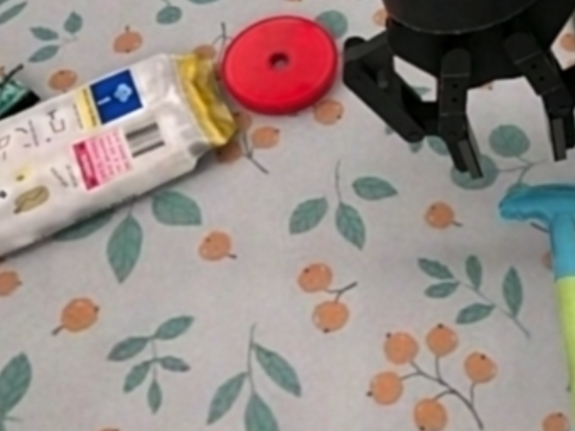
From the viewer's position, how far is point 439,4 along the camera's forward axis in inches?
8.38

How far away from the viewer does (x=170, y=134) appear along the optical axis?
1.601 ft

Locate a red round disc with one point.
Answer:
(263,43)

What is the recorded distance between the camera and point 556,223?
13.94 inches

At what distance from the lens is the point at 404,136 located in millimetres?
307

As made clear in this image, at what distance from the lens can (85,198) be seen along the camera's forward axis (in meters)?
0.49

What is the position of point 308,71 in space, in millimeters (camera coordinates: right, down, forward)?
(19, -120, 509)

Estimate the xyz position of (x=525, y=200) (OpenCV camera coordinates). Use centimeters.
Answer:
(14.6, -0.9, 36.3)

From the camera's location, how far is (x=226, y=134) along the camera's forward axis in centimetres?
49.4

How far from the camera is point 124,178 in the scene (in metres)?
0.49

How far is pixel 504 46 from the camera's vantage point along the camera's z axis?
24.5cm
